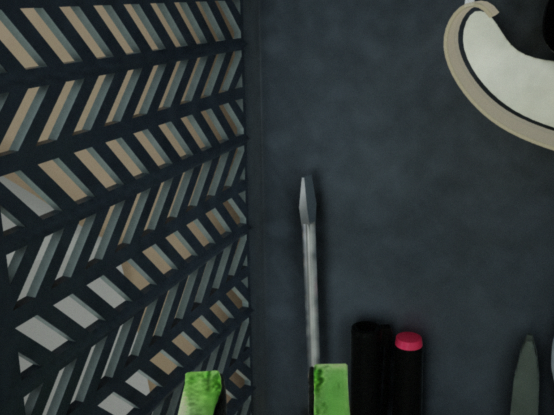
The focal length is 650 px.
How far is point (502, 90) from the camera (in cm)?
18.0
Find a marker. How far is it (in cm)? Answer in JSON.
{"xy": [368, 336], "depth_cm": 22.8}
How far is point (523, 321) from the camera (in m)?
0.219
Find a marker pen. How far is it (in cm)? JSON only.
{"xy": [407, 345], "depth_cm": 22.5}
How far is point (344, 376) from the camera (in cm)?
14.3
